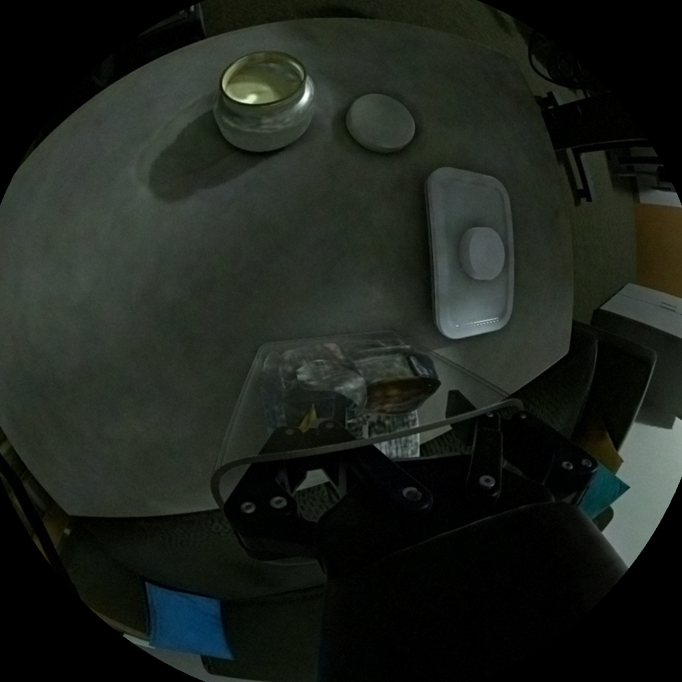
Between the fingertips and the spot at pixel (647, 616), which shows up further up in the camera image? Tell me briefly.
In the camera image, the fingertips appear further up.
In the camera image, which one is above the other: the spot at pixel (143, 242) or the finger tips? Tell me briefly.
In the camera image, the spot at pixel (143, 242) is above the finger tips.
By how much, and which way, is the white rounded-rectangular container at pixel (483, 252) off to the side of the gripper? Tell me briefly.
8.7 centimetres to the right.
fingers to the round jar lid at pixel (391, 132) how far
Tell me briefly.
Around 22.6 centimetres, I'd say.
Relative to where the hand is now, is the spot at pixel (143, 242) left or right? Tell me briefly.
Left, that's it.
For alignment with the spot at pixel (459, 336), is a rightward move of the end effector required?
yes
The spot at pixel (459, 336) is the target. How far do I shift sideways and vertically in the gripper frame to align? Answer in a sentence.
Move the gripper 7.4 centimetres to the right and 3.1 centimetres up.
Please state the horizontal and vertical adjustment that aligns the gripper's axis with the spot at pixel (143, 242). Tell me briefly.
It's 21.2 centimetres to the left and 12.5 centimetres up.
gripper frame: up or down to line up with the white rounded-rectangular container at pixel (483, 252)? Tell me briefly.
You'd move up.
